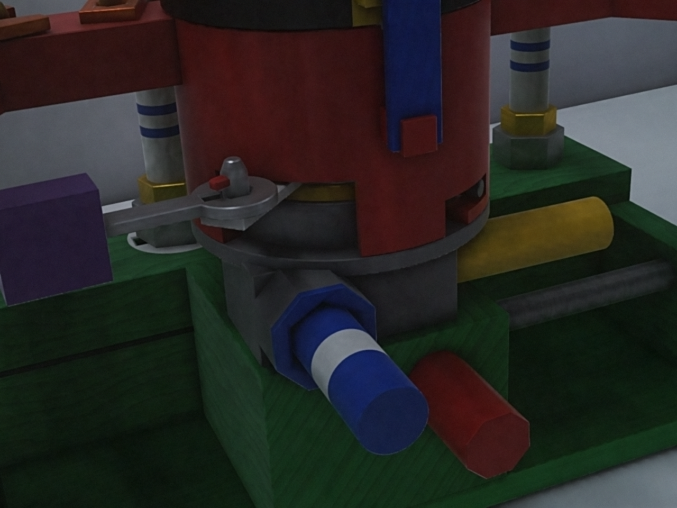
A string stretched from the blue cylinder at (339,342) to the red cylinder at (453,409) would measure 4.2 centimeters.
Checking the blue cylinder at (339,342) against point (91,319), the farther from the camera turns out to be point (91,319).
Point (616,372) sits deeper in the scene than point (442,187), by 9.5 centimeters.
